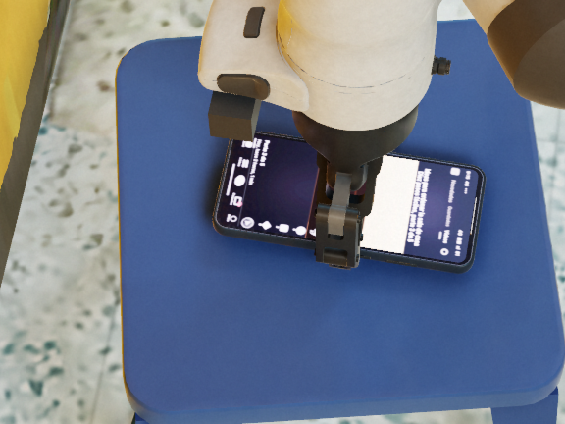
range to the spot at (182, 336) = 1.2 m.
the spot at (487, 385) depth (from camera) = 1.2 m.
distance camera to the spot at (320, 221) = 1.1 m.
